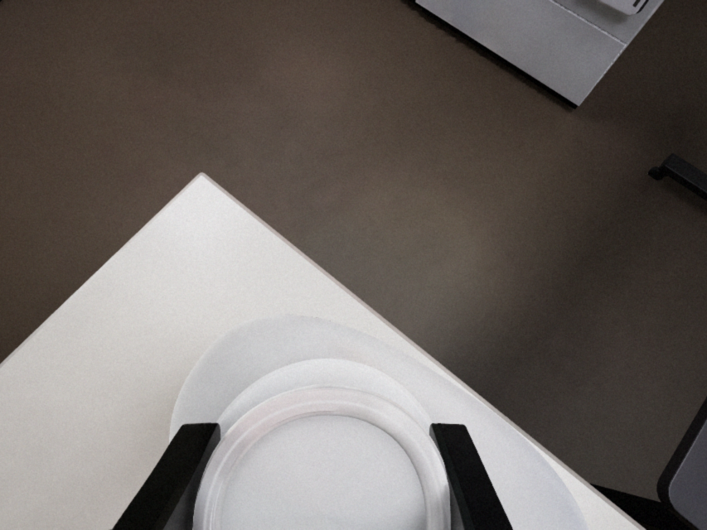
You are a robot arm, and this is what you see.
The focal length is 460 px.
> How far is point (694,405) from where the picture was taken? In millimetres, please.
Point (694,405) sits about 1309mm away.
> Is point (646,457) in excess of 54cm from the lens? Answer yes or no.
yes
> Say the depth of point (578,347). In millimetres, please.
1353mm from the camera.
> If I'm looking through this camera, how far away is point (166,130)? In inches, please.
About 61.0in from the camera.
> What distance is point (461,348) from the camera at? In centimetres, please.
It's about 134.5cm away.
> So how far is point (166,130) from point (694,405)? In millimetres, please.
1814mm
